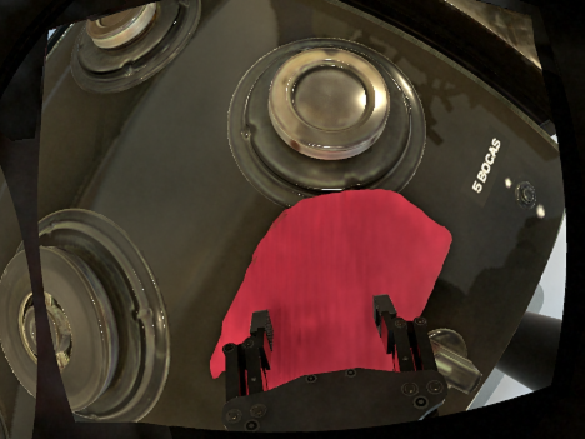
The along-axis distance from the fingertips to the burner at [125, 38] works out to 13.4cm.
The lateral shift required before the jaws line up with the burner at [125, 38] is 16.0cm left.
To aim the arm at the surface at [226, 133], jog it 6.4cm left and 8.5cm up.
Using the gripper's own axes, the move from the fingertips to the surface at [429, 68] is 9.9cm right, 14.3cm up and 11.9cm forward.
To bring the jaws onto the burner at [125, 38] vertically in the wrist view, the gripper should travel 17.7cm up.
